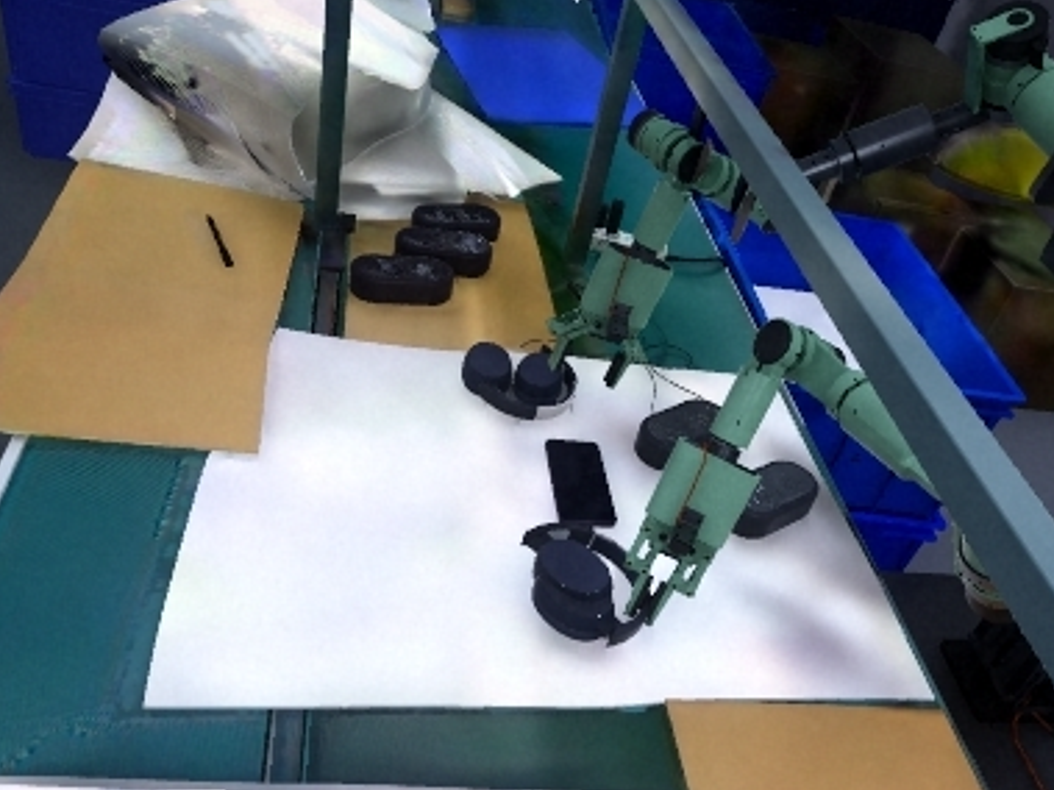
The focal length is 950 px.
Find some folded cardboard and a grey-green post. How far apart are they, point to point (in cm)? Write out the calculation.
Folded cardboard: at (126, 301), depth ≈ 133.2 cm
Grey-green post: at (618, 95), depth ≈ 160.5 cm
Difference across the image ≈ 79.5 cm
Depth difference = 160.5 - 133.2 = 27.3 cm
Straight-line distance = √(difference across the image² + depth difference²) = √(79.5² + 27.3²) = 84.1 cm
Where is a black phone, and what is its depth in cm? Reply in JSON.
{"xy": [590, 507], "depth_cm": 126.5}
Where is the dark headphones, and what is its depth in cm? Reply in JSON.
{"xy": [588, 613], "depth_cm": 103.4}
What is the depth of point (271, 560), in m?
1.08
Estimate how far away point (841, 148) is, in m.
1.44
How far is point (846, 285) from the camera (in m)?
0.78
